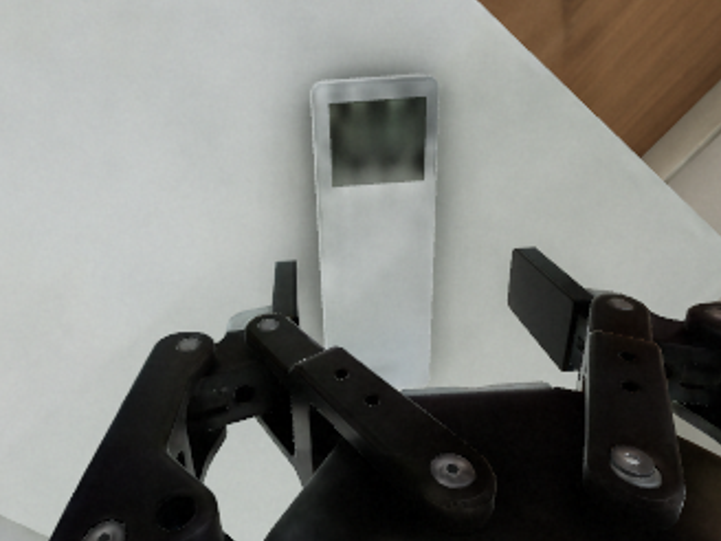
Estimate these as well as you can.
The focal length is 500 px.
the white box at (x=376, y=139) z distance from camera ... 17 cm
shallower of the surface at (x=616, y=385) and the surface at (x=603, y=319) ... the surface at (x=616, y=385)
lens-to-surface at (x=686, y=25) distance ... 82 cm
the surface at (x=401, y=212)/the surface at (x=460, y=405) closer to camera ... the surface at (x=460, y=405)
